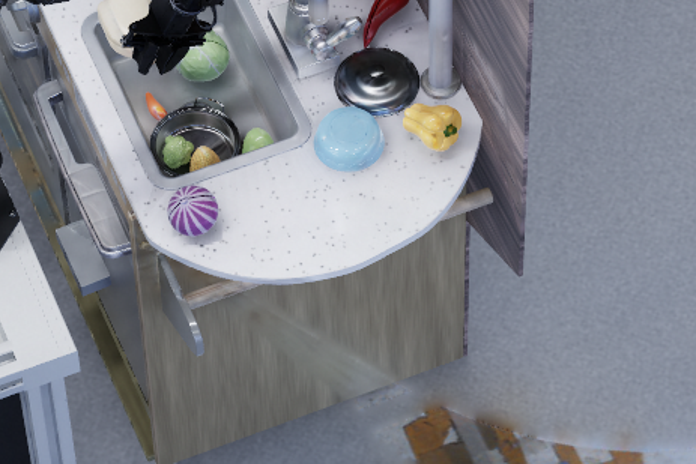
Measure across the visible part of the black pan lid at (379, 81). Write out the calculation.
Actual span ≈ 9.5 cm
Edges: (338, 66), (416, 95)
Span in pixels = √((416 - 338)² + (95 - 66)²) = 83 px
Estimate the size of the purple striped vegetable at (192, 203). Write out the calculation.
Actual span ≈ 5.4 cm
Edges: (192, 184), (192, 235)
Span in pixels = 235 - 184 = 51 px
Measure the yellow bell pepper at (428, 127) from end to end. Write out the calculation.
Actual span ≈ 6.3 cm
Edges: (403, 126), (458, 129)
Span in pixels = √((458 - 403)² + (129 - 126)²) = 55 px
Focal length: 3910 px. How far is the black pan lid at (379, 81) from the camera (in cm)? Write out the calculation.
Distance from the camera = focal length × actual span / span in pixels = 3910 × 9.5 / 83 = 447.5 cm
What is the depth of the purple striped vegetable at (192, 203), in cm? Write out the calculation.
Distance from the camera = focal length × actual span / span in pixels = 3910 × 5.4 / 51 = 414.0 cm
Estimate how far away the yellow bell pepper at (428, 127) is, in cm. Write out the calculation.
Distance from the camera = focal length × actual span / span in pixels = 3910 × 6.3 / 55 = 447.9 cm
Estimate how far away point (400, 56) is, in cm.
432.4
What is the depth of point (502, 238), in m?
4.374
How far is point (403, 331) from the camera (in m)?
4.653
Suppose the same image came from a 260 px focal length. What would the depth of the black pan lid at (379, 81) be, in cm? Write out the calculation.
Distance from the camera = focal length × actual span / span in pixels = 260 × 9.5 / 83 = 29.8 cm
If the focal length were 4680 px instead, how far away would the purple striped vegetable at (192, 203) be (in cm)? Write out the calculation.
Distance from the camera = focal length × actual span / span in pixels = 4680 × 5.4 / 51 = 495.5 cm
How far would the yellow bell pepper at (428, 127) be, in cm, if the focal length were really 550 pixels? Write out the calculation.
Distance from the camera = focal length × actual span / span in pixels = 550 × 6.3 / 55 = 63.0 cm
